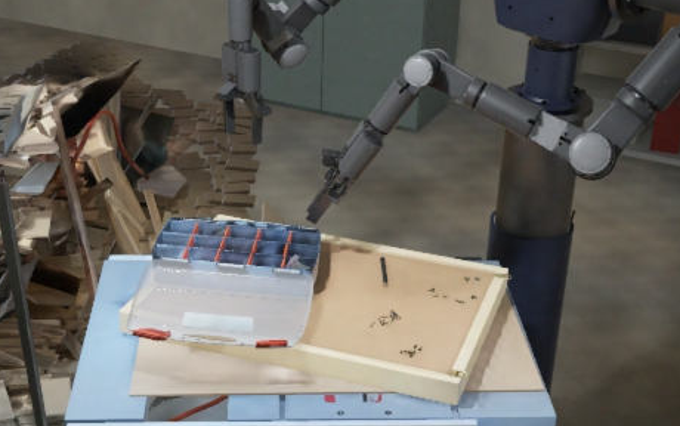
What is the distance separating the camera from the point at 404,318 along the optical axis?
78.41 inches

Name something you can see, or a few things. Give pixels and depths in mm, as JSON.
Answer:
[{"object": "long black bar", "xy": [14, 301], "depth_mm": 2619}, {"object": "shallow wooden tray", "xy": [450, 363], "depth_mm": 1871}, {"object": "organizer box", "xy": [204, 280], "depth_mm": 2001}, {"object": "tan sheet", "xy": [237, 374], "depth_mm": 1884}]

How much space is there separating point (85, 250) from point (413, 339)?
106.7cm

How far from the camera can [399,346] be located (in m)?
1.910

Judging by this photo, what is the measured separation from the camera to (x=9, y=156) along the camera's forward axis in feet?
8.222

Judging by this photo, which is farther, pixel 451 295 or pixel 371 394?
pixel 451 295

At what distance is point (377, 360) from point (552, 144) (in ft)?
1.554

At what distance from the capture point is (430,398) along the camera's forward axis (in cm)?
183.6

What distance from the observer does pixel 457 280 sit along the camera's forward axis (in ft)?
6.955

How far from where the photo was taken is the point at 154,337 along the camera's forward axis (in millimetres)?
1831

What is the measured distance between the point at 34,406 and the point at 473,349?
1264 mm

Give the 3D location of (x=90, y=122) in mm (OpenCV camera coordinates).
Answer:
(-596, -218, 2787)

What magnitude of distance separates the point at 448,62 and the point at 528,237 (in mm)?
550

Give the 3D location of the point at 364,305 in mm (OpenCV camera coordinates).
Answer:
(43, 162, 2028)

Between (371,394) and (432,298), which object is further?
(432,298)

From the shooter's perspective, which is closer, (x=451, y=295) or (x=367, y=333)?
(x=367, y=333)

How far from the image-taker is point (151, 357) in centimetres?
192.2

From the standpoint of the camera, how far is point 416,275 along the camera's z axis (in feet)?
6.988
